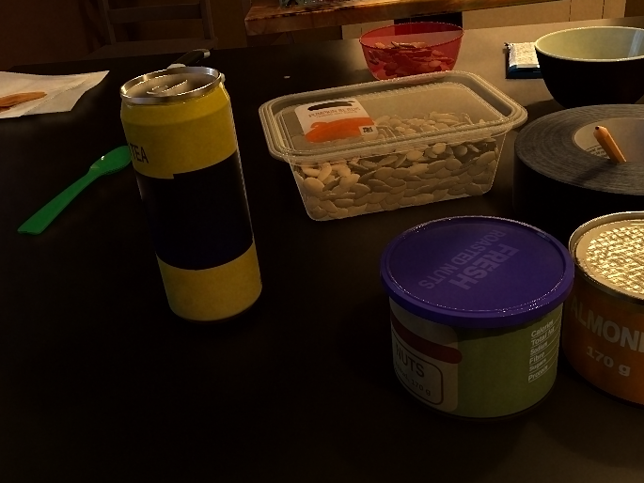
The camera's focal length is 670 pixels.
Operator: Tell me the distance from the camera to the spot at <488, 480>.
A. 29.3 cm
B. 19.2 cm
Robot: A
Operator: From the camera's point of view, is the clear plastic food container seen at <403, 136> more than 60 cm away?
A. Yes
B. No
Robot: B
Operator: Distance of the yellow pencil seen at <609, 142> from the lens?
A. 19.4 cm
B. 37.7 cm
C. 5.2 cm
D. 10.0 cm
Robot: B
Operator: quick q: the drink can seen at <187, 191> under 60 cm from the cam?
A. No
B. Yes
Robot: B
Operator: Nearer to camera: the napkin seen at <15, 83>, or the spot at <210, 398>?
A. the spot at <210, 398>
B. the napkin seen at <15, 83>
Robot: A
Operator: I'd like the distance from the camera to the spot at <371, 330>.
A. 4.7 cm
B. 9.4 cm
C. 19.2 cm
D. 39.0 cm
Robot: D
Operator: distance from camera to the spot at <526, 70>?
A. 115.4 cm
B. 74.2 cm
C. 179.6 cm
D. 47.7 cm
Robot: B
Operator: Relative to the camera, is the spot at <153, 140> farther off than the spot at <500, 476>?
A. Yes
B. No
Robot: A
